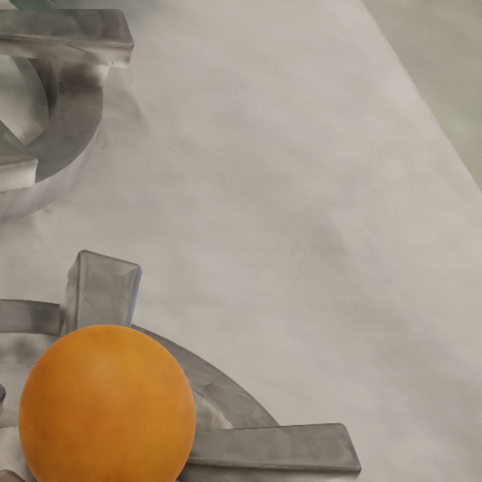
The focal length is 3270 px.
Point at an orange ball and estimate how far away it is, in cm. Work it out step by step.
Pixel: (139, 428)
Opposite edges: (20, 403), (194, 403)
Size in pixels = 194 - 20 = 174 px
Actual size ≈ 4.1 cm
Depth = focal length · actual size / size in pixels = 3270 · 4.1 / 174 = 77.1 cm
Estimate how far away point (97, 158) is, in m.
0.922
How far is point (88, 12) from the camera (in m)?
0.930
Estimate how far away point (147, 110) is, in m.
0.946
